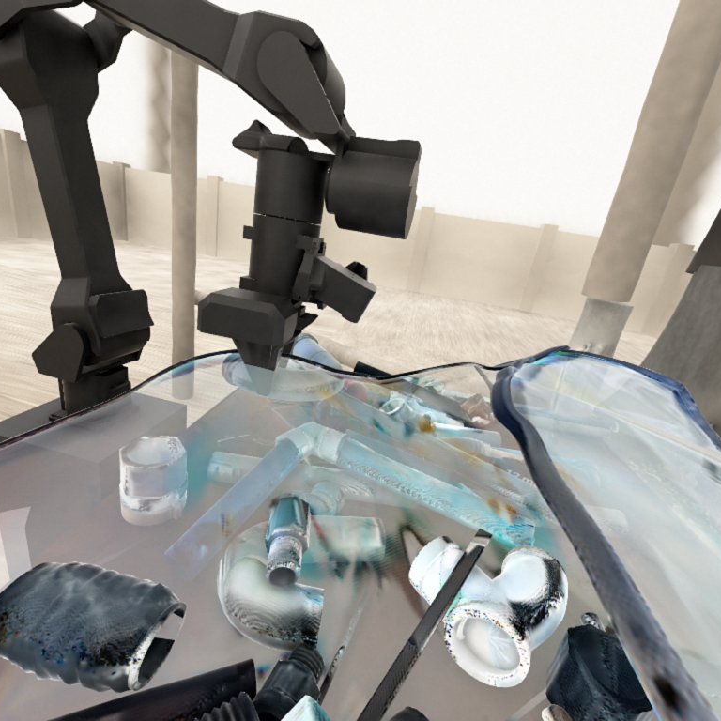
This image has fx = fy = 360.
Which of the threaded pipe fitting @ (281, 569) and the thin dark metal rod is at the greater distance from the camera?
threaded pipe fitting
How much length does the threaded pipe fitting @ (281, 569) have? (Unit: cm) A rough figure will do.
5
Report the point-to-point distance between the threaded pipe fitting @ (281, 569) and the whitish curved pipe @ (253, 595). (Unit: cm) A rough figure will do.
2
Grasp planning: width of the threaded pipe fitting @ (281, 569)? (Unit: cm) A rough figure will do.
3
